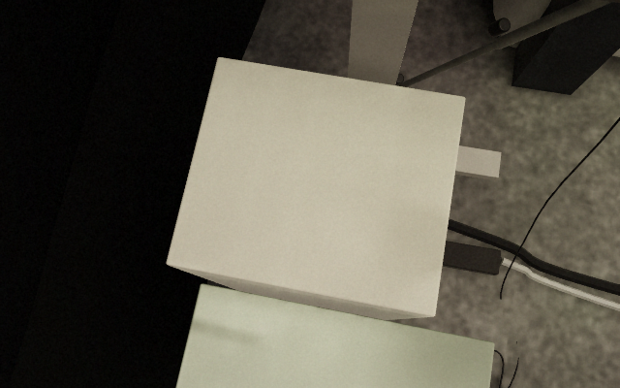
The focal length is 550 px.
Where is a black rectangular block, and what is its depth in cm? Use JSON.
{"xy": [483, 258], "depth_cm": 120.6}
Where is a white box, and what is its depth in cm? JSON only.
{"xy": [358, 178], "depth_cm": 66.4}
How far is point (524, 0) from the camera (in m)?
1.161
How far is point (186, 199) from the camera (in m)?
0.666
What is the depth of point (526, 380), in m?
1.173
